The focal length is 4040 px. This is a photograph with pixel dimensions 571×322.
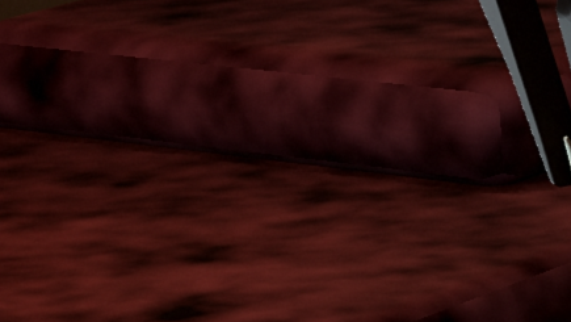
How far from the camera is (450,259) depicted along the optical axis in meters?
2.827

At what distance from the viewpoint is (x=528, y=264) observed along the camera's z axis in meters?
2.805

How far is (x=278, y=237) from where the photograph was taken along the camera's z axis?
2925 mm

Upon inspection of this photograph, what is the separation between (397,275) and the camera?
2793 millimetres

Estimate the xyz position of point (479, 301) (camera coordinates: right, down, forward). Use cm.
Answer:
(13.2, 9.6, 274.7)

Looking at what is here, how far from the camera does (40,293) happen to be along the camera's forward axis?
2.805 metres

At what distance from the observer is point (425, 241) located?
2.885m

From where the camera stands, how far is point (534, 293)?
109.77 inches

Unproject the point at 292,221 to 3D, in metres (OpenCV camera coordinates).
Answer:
(0.005, 0.044, 2.970)

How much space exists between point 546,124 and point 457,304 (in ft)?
5.742

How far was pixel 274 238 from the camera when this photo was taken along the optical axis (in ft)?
9.585

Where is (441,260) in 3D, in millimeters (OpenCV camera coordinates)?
(109, 70, 2825)

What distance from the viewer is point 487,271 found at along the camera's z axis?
9.145 ft
